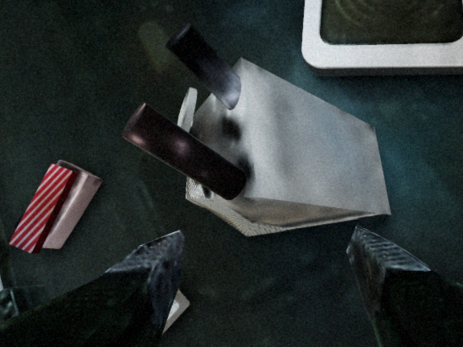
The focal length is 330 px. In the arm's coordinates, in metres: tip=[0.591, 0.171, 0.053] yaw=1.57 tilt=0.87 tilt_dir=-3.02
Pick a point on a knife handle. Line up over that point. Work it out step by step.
Knife handle: at (209, 165)
Where the gripper would land: (300, 261)
Gap right in the picture ≈ -0.026 m
Gap up in the picture ≈ 0.037 m
Picture right, in the arm's axes = (cos(yaw), sin(yaw)) = (cos(1.57), sin(1.57)) = (0.001, 1.000)
Picture up, in the arm's axes = (-sin(yaw), cos(yaw)) = (-1.000, 0.001)
Move = gap right × picture right + gap up × picture up = -0.026 × (0.001, 1.000) + 0.037 × (-1.000, 0.001) = (-0.037, -0.026) m
Target = tip + move = (0.591, 0.171) + (-0.037, -0.026) = (0.554, 0.145) m
Distance to move = √((-0.037)² + (-0.026)²) = 0.045 m
Lined up to begin with (within 0.02 m)? 0.045 ≥ 0.02, so no
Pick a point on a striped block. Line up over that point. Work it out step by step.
Striped block: at (70, 203)
Where the gripper would land: (300, 261)
Gap right in the picture ≈ -0.193 m
Gap up in the picture ≈ 0.048 m
Picture right, in the arm's axes = (cos(yaw), sin(yaw)) = (cos(1.57), sin(1.57)) = (0.001, 1.000)
Picture up, in the arm's axes = (-sin(yaw), cos(yaw)) = (-1.000, 0.001)
Move = gap right × picture right + gap up × picture up = -0.193 × (0.001, 1.000) + 0.048 × (-1.000, 0.001) = (-0.048, -0.193) m
Target = tip + move = (0.591, 0.171) + (-0.048, -0.193) = (0.543, -0.022) m
Distance to move = √((-0.048)² + (-0.193)²) = 0.199 m
Lined up to begin with (within 0.02 m)? 0.199 ≥ 0.02, so no
